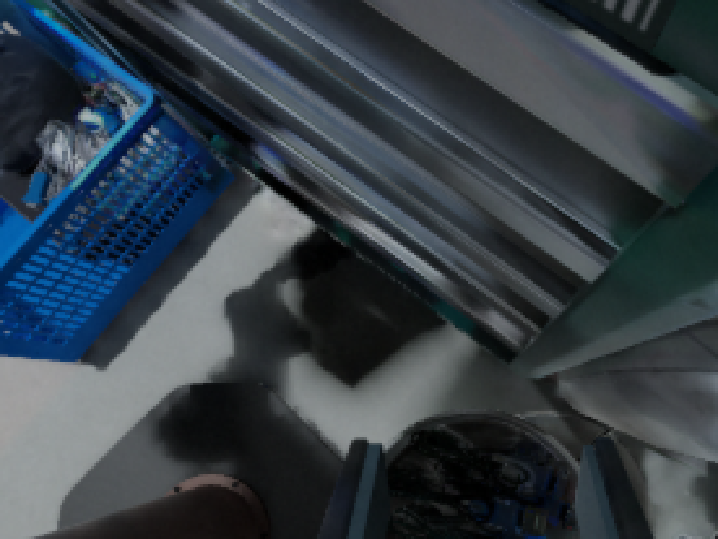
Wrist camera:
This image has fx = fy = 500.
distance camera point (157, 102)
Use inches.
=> 33.3 in
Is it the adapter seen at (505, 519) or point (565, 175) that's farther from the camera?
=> the adapter seen at (505, 519)
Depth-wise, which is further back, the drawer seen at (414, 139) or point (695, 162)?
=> the drawer seen at (414, 139)
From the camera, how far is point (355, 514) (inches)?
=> 3.7 in
